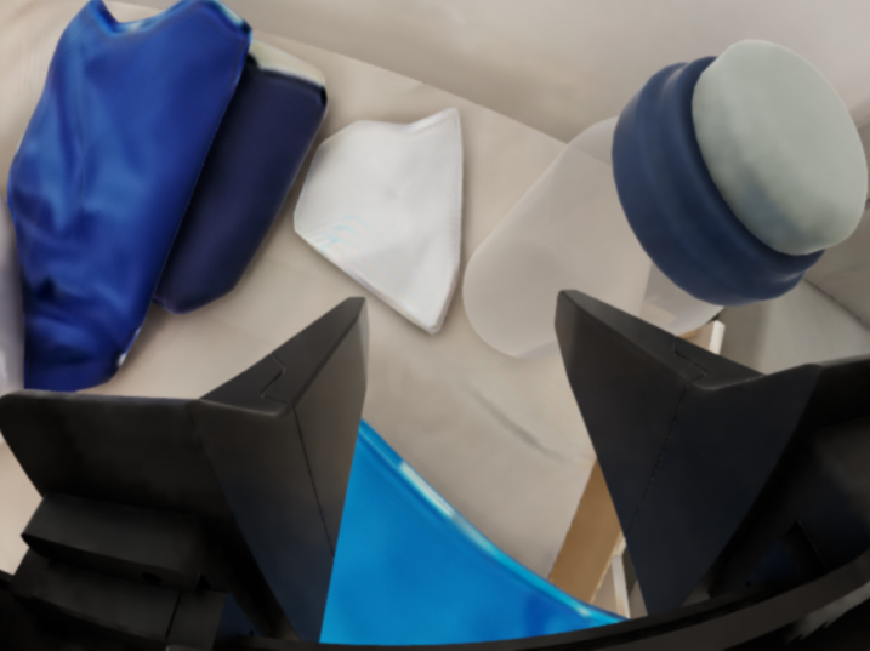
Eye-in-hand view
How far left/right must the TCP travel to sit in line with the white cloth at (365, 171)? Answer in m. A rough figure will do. 0.04 metres to the left.
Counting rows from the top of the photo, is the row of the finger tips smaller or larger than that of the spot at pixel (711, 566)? Smaller.
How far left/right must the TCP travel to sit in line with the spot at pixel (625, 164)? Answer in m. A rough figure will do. 0.04 metres to the right.
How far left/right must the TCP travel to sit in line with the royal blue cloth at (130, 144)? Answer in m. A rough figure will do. 0.17 metres to the left.
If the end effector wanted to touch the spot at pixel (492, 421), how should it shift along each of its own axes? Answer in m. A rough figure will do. 0.04 metres to the right, 0.15 metres down, 0.13 metres forward.
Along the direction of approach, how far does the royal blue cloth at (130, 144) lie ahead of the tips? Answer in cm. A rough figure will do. 15 centimetres.
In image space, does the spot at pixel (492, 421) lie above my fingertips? No.
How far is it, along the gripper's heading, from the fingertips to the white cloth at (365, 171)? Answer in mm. 188 millimetres.
